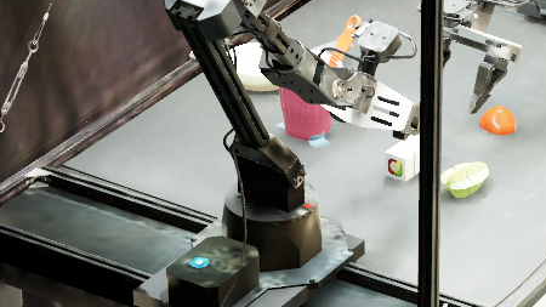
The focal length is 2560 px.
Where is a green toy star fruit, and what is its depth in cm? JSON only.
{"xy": [455, 181], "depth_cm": 358.8}
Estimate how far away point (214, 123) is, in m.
3.805
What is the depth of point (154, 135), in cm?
376.9
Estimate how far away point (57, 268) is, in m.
3.433
